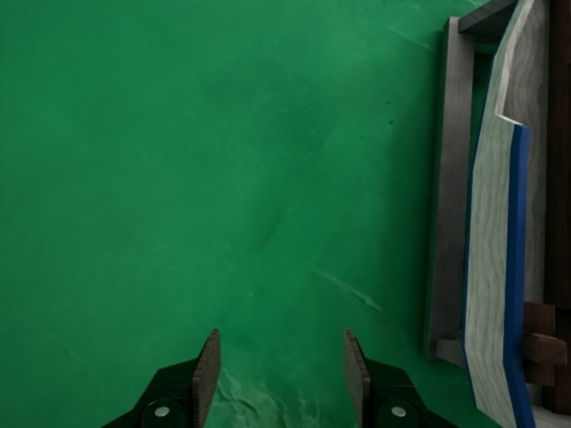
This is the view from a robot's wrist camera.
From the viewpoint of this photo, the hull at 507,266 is 6.6 in away.
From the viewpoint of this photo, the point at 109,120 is 11.7 in away.
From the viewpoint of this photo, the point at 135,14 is 12.2 in away.
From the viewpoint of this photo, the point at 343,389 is 10.4 in away.
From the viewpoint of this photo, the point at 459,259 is 10.3 in away.
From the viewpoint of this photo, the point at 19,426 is 10.4 in away.
